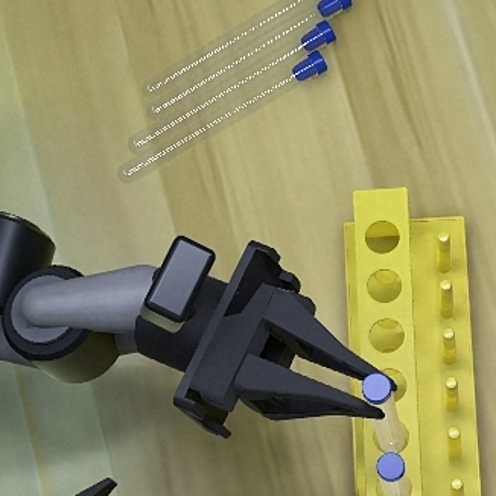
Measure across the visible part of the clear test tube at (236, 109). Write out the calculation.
True size ≈ 15.6 cm
Edge pixels: (117, 179), (313, 65)
Size in the image = √((313 - 117)² + (179 - 65)²) = 227 px
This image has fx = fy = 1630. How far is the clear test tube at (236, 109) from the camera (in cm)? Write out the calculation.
Depth = focal length · true size / size in the image = 1630 · 15.6 / 227 = 112.0 cm
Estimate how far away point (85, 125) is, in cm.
114.1
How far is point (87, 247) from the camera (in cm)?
112.2
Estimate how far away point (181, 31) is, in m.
1.15
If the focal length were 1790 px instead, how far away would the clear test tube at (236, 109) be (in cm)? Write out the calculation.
Depth = focal length · true size / size in the image = 1790 · 15.6 / 227 = 123.0 cm
